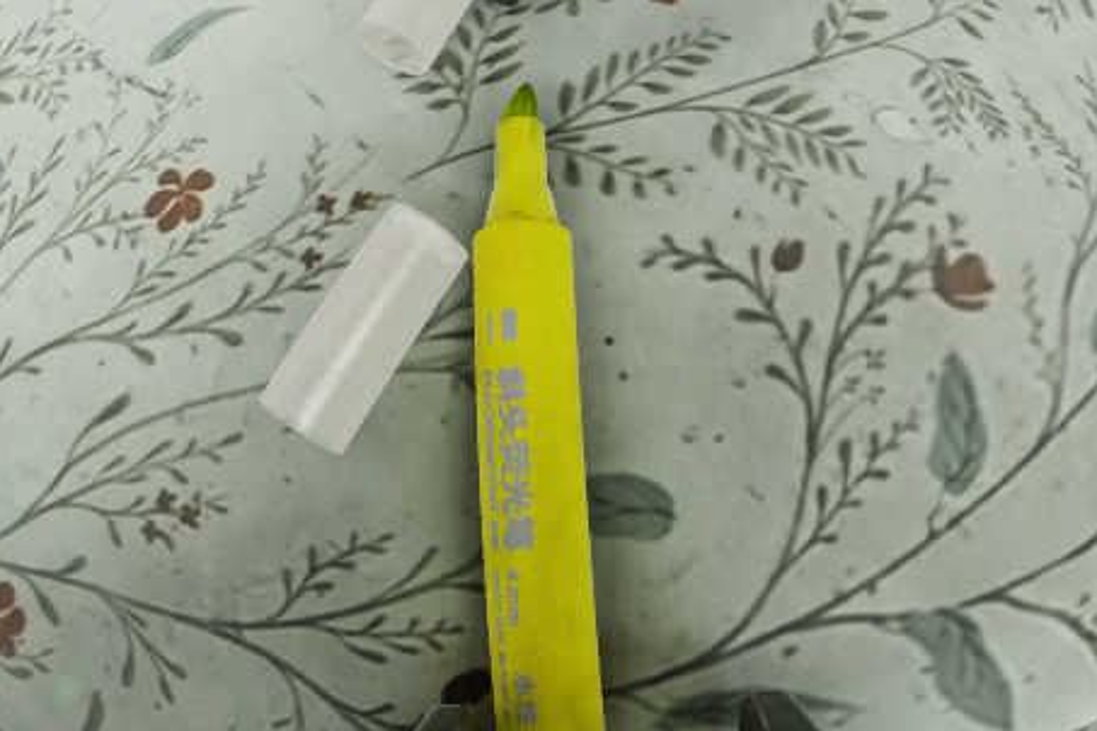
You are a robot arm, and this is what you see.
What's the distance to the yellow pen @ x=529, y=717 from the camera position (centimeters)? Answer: 9.1 cm
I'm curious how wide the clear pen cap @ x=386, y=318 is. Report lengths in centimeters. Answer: 1.4 cm
